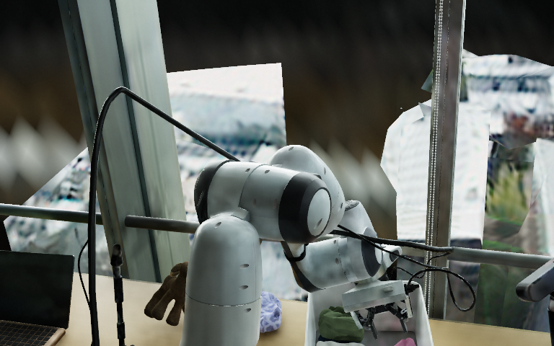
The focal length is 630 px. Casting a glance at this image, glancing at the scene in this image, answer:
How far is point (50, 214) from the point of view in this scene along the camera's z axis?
2095 millimetres

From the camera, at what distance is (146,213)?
215.9cm

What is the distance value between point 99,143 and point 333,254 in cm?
52.6

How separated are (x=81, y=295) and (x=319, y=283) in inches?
39.08

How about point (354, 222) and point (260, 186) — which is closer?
point (260, 186)

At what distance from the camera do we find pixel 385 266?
1.37 m

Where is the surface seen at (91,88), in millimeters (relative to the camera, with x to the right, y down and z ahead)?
(-532, -243, 1802)

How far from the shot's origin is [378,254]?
1269 mm

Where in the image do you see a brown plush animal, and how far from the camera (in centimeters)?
(154, 310), 173.0 centimeters

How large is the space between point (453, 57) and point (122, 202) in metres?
1.10

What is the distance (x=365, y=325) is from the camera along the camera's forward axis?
1.45m

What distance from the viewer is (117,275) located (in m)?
1.43

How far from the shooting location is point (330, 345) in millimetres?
1587

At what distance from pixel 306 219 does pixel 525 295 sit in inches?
14.27

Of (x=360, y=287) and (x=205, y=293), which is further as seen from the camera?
(x=360, y=287)

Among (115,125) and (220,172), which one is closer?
(220,172)

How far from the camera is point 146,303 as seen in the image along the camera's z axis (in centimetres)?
190.2

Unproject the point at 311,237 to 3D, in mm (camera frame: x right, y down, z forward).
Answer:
(50, 92, 899)
